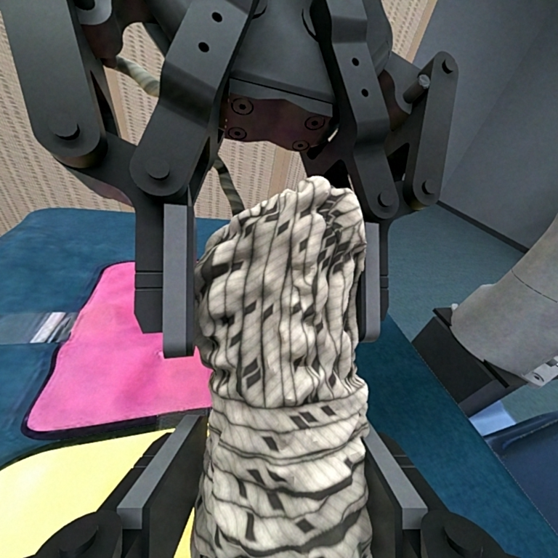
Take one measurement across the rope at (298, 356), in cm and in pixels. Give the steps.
True size ≈ 4.3 cm
Opposite edges: (199, 356), (355, 356)
Size in pixels = 355 − 199 = 156 px
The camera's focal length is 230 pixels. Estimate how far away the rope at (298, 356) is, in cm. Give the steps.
Distance from the camera = focal length × true size ÷ size in pixels = 230 × 4.3 ÷ 156 = 6.3 cm
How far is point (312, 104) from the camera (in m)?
0.07
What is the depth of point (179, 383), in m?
0.28
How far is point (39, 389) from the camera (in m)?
0.25
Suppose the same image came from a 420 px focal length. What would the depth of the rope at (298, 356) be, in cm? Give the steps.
Distance from the camera = focal length × true size ÷ size in pixels = 420 × 4.3 ÷ 156 = 11.6 cm
